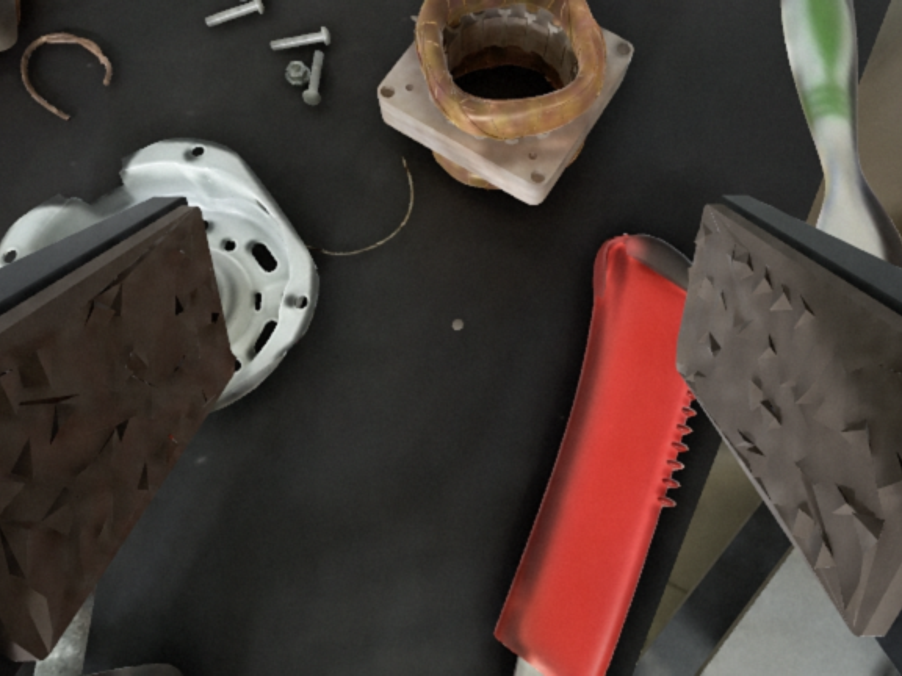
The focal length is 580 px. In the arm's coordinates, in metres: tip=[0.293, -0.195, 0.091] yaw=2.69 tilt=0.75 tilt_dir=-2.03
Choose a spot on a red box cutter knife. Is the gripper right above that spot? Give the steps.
Red box cutter knife: pixel (562, 554)
Going straight down, the gripper lands at: (458, 415)
Gap right in the image ≈ 0.030 m
Gap up in the image ≈ -0.044 m
Image right, in the arm's axes = (cos(yaw), sin(yaw)) = (cos(2.69), sin(2.69)) = (-0.900, 0.436)
Image up, in the arm's axes = (-sin(yaw), cos(yaw)) = (-0.436, -0.900)
Move = gap right · image right + gap up · image up = 0.030 · (-0.900, 0.436) + (-0.044) · (-0.436, -0.900) = (-0.008, 0.053) m
Target = tip + move = (0.293, -0.195) + (-0.008, 0.053) = (0.285, -0.142) m
Length of the move = √((-0.008)² + 0.053²) = 0.054 m
Lined up (within 0.02 m)? 0.054 ≥ 0.02, so no
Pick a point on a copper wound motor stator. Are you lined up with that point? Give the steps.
Copper wound motor stator: pixel (523, 135)
Going straight down, the gripper lands at: (458, 415)
Gap right in the image ≈ 0.022 m
Gap up in the image ≈ 0.084 m
Image right, in the arm's axes = (cos(yaw), sin(yaw)) = (cos(2.69), sin(2.69)) = (-0.900, 0.436)
Image up, in the arm's axes = (-sin(yaw), cos(yaw)) = (-0.436, -0.900)
Move = gap right · image right + gap up · image up = 0.022 · (-0.900, 0.436) + 0.084 · (-0.436, -0.900) = (-0.056, -0.066) m
Target = tip + move = (0.293, -0.195) + (-0.056, -0.066) = (0.237, -0.261) m
Length of the move = √((-0.056)² + (-0.066)²) = 0.087 m
Lined up (within 0.02 m)? 0.087 ≥ 0.02, so no
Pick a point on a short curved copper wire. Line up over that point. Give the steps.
Short curved copper wire: pixel (25, 57)
Going straight down, the gripper lands at: (458, 415)
Gap right in the image ≈ -0.166 m
Gap up in the image ≈ 0.141 m
Image right, in the arm's axes = (cos(yaw), sin(yaw)) = (cos(2.69), sin(2.69)) = (-0.900, 0.436)
Image up, in the arm's axes = (-sin(yaw), cos(yaw)) = (-0.436, -0.900)
Move = gap right · image right + gap up · image up = -0.166 · (-0.900, 0.436) + 0.141 · (-0.436, -0.900) = (0.088, -0.199) m
Target = tip + move = (0.293, -0.195) + (0.088, -0.199) = (0.381, -0.394) m
Length of the move = √(0.088² + (-0.199)²) = 0.218 m
Lined up already (within 0.02 m)? 0.218 ≥ 0.02, so no
